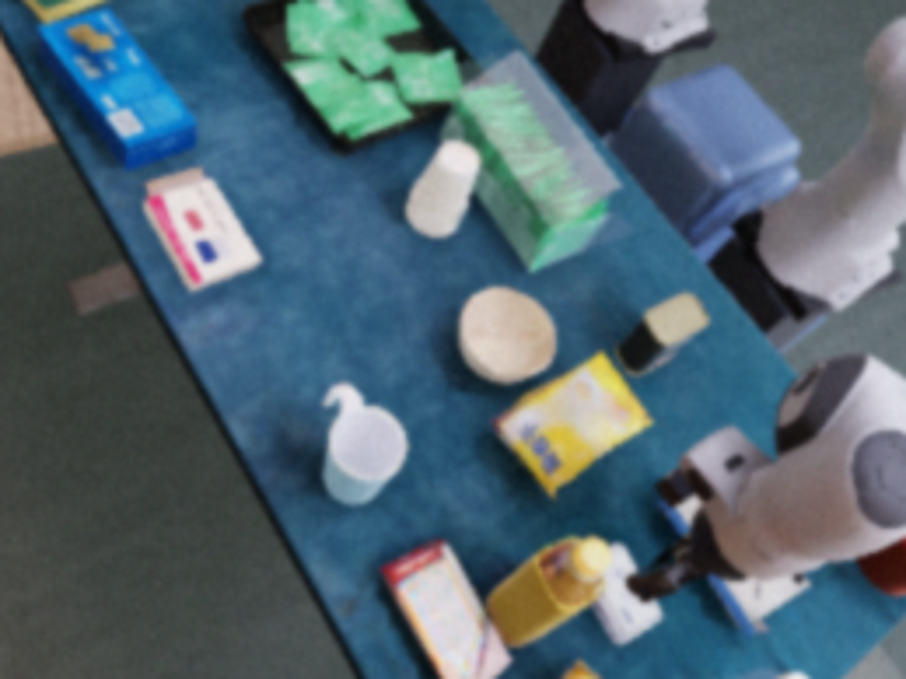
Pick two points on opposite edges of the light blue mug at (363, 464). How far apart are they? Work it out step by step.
Actual size: about 9.5 cm
Opposite edges: (363, 406), (363, 500)
Apparent size = 500 - 406 = 94 px
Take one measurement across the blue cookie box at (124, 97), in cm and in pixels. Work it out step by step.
Actual size: about 22.3 cm
Opposite edges: (66, 19), (170, 157)
Apparent size = sqrt((170 - 66)^2 + (157 - 19)^2) = 173 px
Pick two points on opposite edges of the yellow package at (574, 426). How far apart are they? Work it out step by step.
Actual size: about 10.0 cm
Opposite edges: (542, 385), (598, 456)
Apparent size = sqrt((598 - 542)^2 + (456 - 385)^2) = 90 px
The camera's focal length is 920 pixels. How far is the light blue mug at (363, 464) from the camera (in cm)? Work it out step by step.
Depth = focal length * actual size / apparent size = 920 * 9.5 / 94 = 93.0 cm
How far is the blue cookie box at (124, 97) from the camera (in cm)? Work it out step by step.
Depth = focal length * actual size / apparent size = 920 * 22.3 / 173 = 118.6 cm
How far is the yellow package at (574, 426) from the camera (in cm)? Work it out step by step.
Depth = focal length * actual size / apparent size = 920 * 10.0 / 90 = 102.2 cm
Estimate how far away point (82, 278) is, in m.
1.83
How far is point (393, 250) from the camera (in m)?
1.17
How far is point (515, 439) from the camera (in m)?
1.01
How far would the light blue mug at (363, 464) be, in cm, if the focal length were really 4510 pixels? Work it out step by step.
Depth = focal length * actual size / apparent size = 4510 * 9.5 / 94 = 455.8 cm
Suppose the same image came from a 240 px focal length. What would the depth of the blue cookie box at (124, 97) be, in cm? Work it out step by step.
Depth = focal length * actual size / apparent size = 240 * 22.3 / 173 = 30.9 cm
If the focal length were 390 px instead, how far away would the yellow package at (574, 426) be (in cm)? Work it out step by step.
Depth = focal length * actual size / apparent size = 390 * 10.0 / 90 = 43.3 cm
